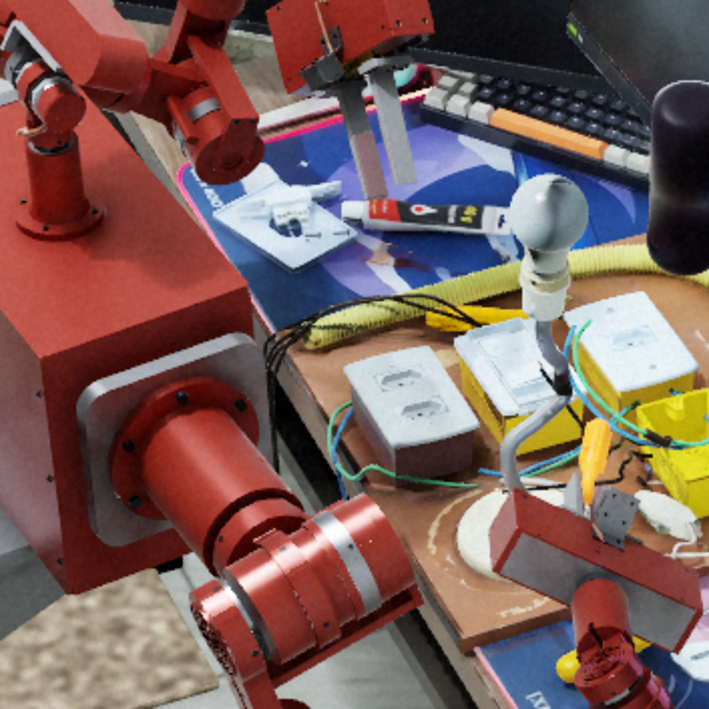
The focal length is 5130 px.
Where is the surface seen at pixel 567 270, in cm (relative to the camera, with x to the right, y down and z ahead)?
(16.8, -6.7, 405.4)

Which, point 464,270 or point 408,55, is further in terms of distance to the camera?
point 464,270

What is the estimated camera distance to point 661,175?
12.633 feet

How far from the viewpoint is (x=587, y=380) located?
4380mm

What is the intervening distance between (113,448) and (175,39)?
712mm

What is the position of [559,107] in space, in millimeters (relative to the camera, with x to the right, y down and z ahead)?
(186, -225, 4677)

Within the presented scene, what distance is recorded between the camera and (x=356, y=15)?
4146 mm

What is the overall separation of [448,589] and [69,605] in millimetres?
1245

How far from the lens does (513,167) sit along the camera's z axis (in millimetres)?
4662

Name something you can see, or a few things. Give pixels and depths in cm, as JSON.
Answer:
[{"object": "double outlet", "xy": [402, 430], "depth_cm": 425.5}, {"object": "desk lamp", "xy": [551, 217], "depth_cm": 399.5}]

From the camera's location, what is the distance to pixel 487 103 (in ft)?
15.413

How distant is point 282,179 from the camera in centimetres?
466.8

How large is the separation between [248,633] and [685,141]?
54.1 centimetres

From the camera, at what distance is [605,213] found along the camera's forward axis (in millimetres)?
4598

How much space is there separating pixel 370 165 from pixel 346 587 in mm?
698

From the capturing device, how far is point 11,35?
3.750 metres
